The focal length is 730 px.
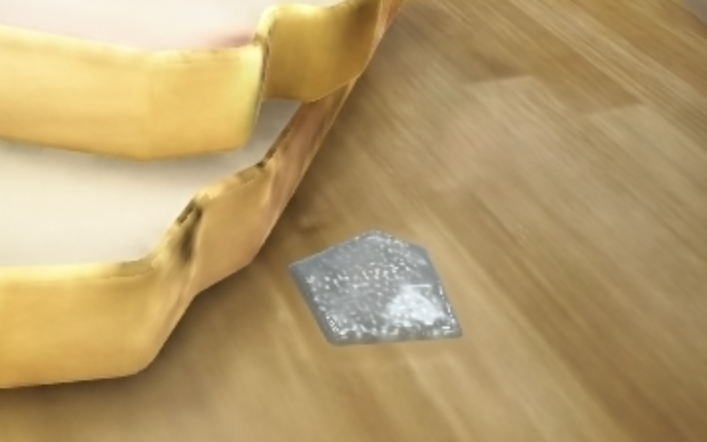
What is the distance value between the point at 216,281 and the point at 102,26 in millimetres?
44

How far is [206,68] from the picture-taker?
0.320ft

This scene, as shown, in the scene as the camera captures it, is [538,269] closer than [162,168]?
No

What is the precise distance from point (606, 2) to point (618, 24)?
18 mm

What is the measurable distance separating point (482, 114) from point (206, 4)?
9.1cm

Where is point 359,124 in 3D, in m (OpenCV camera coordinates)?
(0.001, -0.022, 0.163)

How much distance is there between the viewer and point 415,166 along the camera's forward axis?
15.7 cm

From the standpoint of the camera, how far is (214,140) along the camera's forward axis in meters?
0.106

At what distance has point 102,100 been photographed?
9.5 cm

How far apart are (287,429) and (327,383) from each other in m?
0.010

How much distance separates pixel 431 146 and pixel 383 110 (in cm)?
1.5

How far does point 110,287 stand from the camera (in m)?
0.089

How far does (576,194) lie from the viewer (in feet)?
0.540

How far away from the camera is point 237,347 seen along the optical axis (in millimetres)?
110

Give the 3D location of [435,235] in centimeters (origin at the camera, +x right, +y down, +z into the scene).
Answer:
(1.5, 0.3, 14.1)

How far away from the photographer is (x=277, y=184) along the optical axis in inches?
4.68

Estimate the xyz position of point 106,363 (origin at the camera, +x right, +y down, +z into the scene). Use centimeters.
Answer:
(-3.3, 1.9, 9.7)

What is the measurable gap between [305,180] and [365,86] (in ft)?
0.140

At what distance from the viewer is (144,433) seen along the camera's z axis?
0.315 ft

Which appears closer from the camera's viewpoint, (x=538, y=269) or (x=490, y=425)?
(x=490, y=425)
